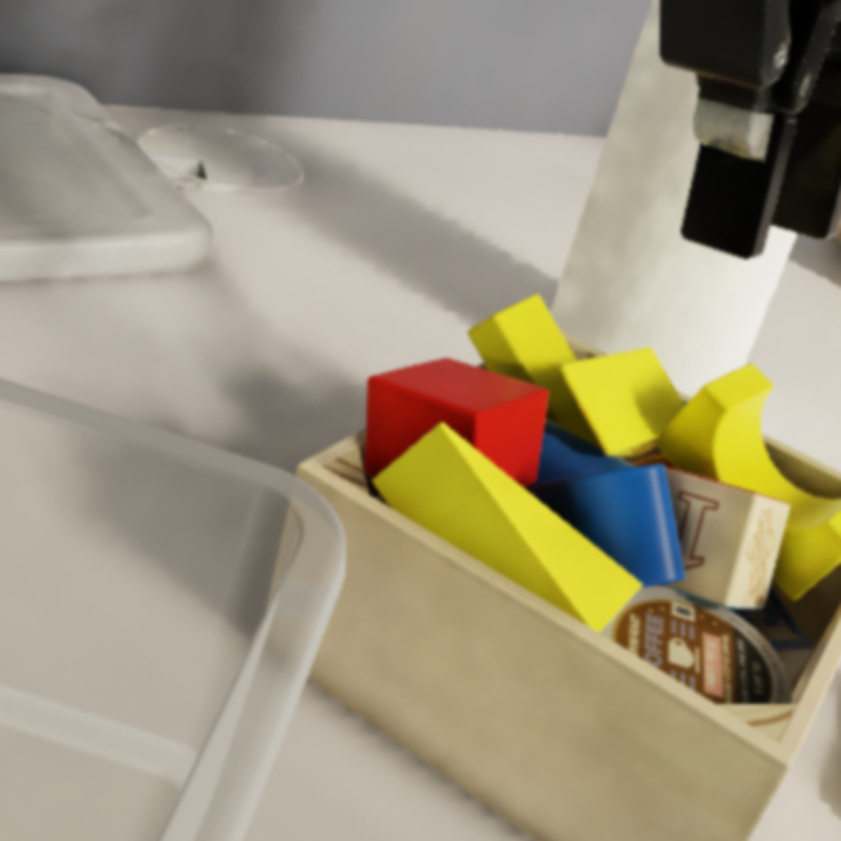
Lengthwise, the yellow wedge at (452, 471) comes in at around 62 mm.
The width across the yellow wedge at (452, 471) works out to 19 mm.
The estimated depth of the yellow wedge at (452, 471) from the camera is 243 mm.
